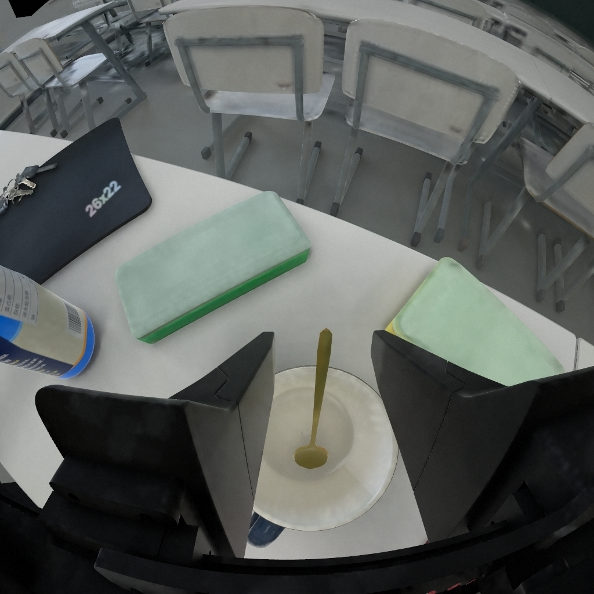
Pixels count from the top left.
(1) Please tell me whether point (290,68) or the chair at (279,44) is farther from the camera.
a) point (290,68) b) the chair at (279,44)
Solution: a) point (290,68)
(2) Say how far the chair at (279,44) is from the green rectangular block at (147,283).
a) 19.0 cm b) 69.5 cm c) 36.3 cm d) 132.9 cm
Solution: b) 69.5 cm
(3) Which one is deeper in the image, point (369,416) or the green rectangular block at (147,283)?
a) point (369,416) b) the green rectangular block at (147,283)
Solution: b) the green rectangular block at (147,283)
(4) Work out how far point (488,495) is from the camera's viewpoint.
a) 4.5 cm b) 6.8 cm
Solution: a) 4.5 cm
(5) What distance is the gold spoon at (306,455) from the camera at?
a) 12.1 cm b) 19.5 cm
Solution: b) 19.5 cm
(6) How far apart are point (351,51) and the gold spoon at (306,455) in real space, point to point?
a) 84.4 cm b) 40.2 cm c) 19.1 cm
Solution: a) 84.4 cm
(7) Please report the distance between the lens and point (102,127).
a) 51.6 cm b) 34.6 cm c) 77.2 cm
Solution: b) 34.6 cm
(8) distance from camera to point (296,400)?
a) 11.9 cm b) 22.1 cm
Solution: b) 22.1 cm
